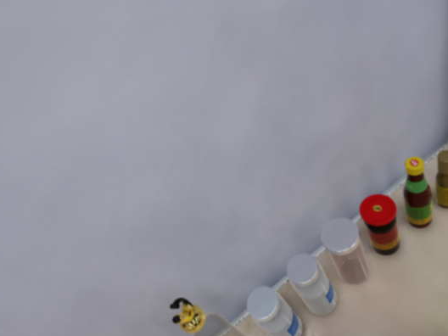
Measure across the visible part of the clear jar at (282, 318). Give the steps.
Physical size ~ 5.9 cm
Endpoints: (268, 334), (291, 309)
Size in the image = sqrt((291 - 268)**2 + (334 - 309)**2) = 34 px
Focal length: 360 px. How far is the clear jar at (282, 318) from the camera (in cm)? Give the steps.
Depth = focal length * physical size / size in the image = 360 * 5.9 / 34 = 62.5 cm
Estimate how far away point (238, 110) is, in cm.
53.7
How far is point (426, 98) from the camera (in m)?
0.775
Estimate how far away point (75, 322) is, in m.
0.570
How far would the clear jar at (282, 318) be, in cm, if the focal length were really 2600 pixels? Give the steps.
Depth = focal length * physical size / size in the image = 2600 * 5.9 / 34 = 451.2 cm
